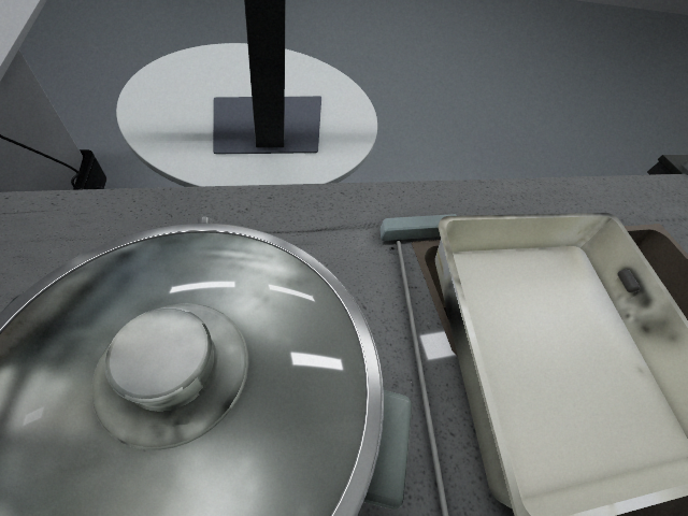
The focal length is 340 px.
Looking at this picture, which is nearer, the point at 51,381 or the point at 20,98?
the point at 51,381

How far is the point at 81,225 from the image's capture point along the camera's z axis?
0.394 meters

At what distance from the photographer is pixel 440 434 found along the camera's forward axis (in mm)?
326

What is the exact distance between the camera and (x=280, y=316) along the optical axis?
0.207 metres

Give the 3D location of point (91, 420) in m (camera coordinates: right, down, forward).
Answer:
(-0.118, 0.076, 0.158)

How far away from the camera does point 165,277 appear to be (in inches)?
8.21

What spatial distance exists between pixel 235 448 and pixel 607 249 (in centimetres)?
52.9

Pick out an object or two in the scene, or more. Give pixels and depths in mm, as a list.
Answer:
- monitor [249,128]: 751 mm
- pot [392,477]: 208 mm

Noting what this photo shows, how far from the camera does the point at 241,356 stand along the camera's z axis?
0.593 feet

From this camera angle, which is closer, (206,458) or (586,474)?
(206,458)

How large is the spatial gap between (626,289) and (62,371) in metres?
0.565

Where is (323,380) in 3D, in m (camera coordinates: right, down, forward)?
(-0.012, 0.070, 0.194)

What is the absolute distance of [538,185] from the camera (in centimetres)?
57.7

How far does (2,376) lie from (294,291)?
15.5 centimetres

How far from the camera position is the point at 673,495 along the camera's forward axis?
274mm

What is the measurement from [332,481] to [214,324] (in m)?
0.103

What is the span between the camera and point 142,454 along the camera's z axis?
0.505 feet

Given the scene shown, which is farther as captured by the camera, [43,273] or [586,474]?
[43,273]
